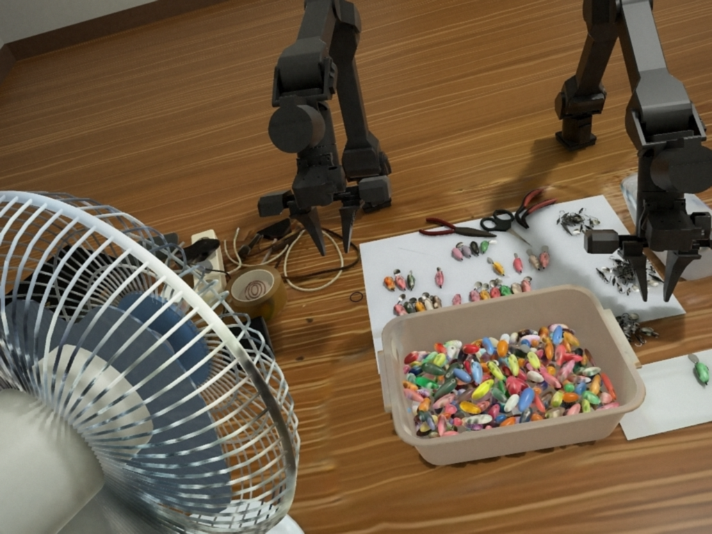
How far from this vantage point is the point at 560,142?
4.005 ft

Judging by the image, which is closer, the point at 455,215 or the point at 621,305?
the point at 621,305

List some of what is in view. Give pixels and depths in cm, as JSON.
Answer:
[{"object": "white desk fan", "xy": [84, 439], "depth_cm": 39.8}]

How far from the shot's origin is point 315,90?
0.710 m

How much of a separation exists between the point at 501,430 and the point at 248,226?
755 millimetres

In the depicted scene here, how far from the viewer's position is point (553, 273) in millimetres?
947

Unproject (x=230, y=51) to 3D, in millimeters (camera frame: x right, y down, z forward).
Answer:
(-469, -806, 2068)

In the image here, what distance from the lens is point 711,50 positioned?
1385mm

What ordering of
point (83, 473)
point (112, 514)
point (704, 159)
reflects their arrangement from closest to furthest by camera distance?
1. point (83, 473)
2. point (112, 514)
3. point (704, 159)

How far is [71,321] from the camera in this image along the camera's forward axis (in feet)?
1.119

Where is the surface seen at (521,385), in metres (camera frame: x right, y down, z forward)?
(0.224, 0.160, 0.747)

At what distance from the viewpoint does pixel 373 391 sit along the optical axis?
84.8cm

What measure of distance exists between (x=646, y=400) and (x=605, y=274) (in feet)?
0.793

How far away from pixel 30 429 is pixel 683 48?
163.3cm

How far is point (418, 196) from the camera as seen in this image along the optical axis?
1185 mm

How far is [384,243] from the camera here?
1093 millimetres

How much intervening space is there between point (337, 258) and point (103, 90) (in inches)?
56.62
